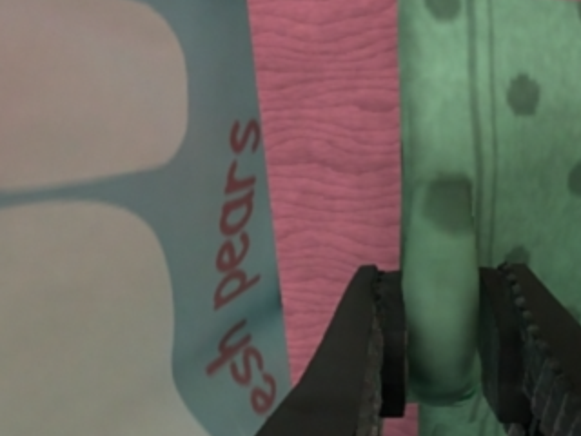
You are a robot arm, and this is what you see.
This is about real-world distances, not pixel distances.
Euclidean the spot at pixel (465, 168)–the spot at pixel (503, 222): 18 millimetres
the spot at pixel (429, 217) range from camera: 83 millimetres
Euclidean distance the spot at pixel (529, 335) to the spot at pixel (429, 217): 26 millimetres
the spot at pixel (389, 80) depth estimate: 177 millimetres
the spot at pixel (465, 168) depth estimate: 91 millimetres
measured depth of the spot at pixel (420, 200): 87 millimetres
